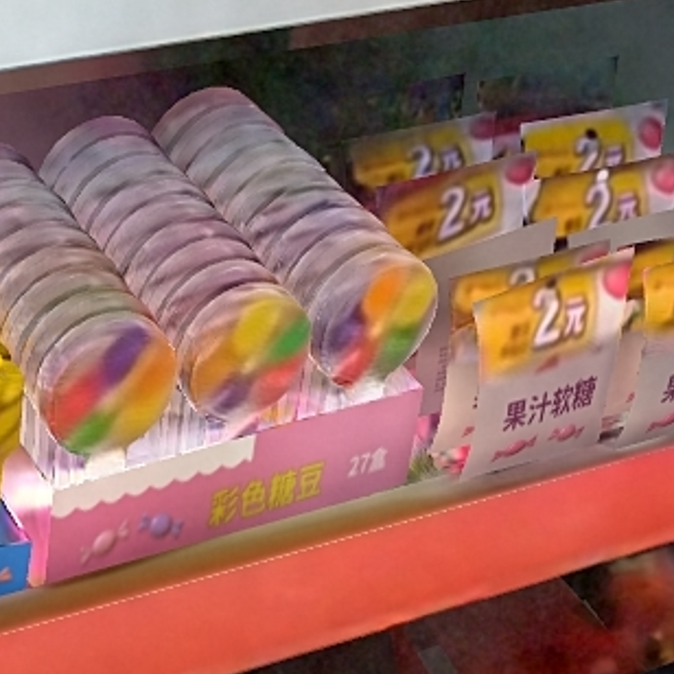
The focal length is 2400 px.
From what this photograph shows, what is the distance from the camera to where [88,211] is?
40.38 inches

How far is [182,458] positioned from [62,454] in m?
0.049

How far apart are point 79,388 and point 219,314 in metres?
0.069

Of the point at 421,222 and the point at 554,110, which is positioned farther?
the point at 554,110

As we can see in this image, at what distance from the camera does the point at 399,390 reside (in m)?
1.072

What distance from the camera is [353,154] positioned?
111.6cm

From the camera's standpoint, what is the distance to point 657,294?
107.2 centimetres

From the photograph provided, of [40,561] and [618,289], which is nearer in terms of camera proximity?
[40,561]

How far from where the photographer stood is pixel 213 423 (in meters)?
1.002

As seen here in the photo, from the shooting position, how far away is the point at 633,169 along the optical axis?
115.2 centimetres

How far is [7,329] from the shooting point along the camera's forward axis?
951 mm

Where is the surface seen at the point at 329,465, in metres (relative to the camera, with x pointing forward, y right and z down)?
(1.045, -0.003, 0.056)

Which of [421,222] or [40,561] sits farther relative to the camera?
[421,222]

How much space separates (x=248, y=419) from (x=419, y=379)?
12.4 centimetres

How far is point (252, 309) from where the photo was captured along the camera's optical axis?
96.5cm

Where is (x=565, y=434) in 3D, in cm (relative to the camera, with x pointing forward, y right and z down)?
(108.9, 10.4, 4.4)

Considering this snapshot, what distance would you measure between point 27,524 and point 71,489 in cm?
3.4

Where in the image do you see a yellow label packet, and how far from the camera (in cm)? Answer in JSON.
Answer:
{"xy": [535, 335], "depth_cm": 104.3}
